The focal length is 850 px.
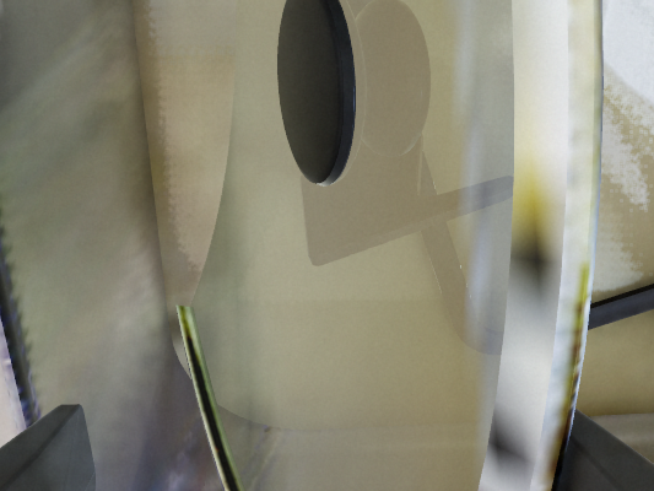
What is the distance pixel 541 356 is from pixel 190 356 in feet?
0.796

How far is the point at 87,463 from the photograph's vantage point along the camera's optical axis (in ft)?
0.374

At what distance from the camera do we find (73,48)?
216 mm

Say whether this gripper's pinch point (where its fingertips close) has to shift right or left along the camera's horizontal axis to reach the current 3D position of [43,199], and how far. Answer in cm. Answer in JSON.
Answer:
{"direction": "left", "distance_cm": 6.3}

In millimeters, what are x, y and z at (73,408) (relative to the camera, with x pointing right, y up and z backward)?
(-32, -21, -109)

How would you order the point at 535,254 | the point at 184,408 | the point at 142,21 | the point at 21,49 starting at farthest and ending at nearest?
the point at 184,408 > the point at 142,21 > the point at 21,49 > the point at 535,254

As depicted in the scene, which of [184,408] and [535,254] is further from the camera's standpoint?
[184,408]

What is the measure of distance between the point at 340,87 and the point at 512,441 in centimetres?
11.8

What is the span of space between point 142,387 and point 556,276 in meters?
0.228

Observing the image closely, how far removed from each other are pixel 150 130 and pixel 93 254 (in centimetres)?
7.3

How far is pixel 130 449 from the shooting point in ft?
0.909

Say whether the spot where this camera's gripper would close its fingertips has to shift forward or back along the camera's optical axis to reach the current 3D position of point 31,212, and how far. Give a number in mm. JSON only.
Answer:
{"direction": "forward", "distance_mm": 73}

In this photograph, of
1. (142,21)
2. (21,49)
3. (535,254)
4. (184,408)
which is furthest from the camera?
(184,408)

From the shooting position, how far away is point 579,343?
8.9 centimetres

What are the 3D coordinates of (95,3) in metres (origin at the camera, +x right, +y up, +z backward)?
(-0.064, 0.067, -0.234)

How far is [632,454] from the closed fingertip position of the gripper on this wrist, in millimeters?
43

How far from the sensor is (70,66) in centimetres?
21.4

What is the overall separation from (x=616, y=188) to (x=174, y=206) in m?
0.165

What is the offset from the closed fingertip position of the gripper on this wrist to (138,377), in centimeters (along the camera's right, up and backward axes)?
(-6.1, -1.9, -17.0)

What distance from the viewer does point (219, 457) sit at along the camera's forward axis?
0.952 ft

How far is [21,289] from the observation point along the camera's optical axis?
7.23 inches

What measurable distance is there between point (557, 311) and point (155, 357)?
0.242m

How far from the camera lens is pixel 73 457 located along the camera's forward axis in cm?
10.7

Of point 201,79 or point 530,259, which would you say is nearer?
point 530,259

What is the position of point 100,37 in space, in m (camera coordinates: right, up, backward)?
(-0.064, 0.058, -0.239)

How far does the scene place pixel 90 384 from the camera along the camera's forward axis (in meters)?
0.233
